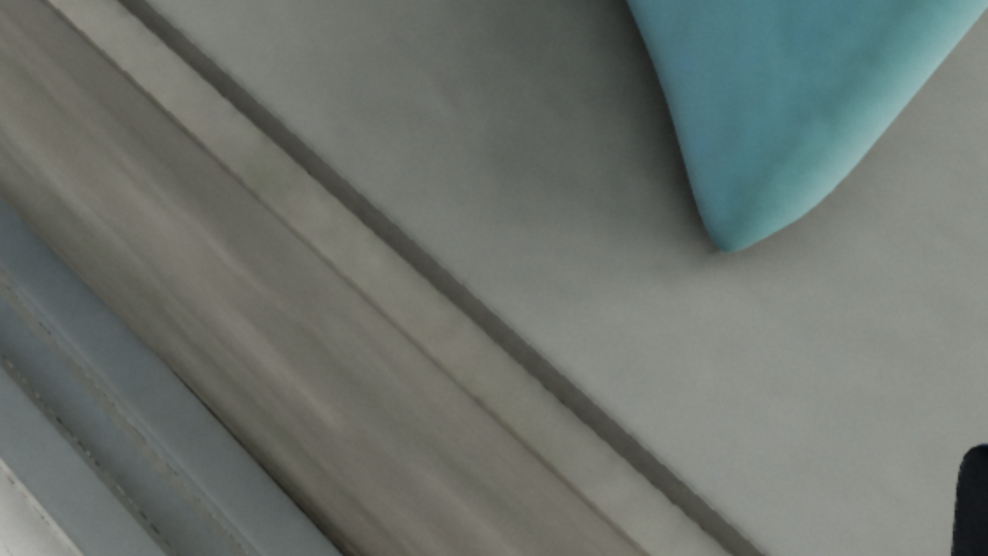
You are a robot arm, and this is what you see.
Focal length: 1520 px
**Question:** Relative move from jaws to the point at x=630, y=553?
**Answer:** 1.5 inches to the right, 1.5 inches down, 2.6 inches forward

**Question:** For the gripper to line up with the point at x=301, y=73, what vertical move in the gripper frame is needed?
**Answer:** 0.6 inches up

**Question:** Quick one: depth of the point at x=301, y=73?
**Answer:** approximately 7.8 inches

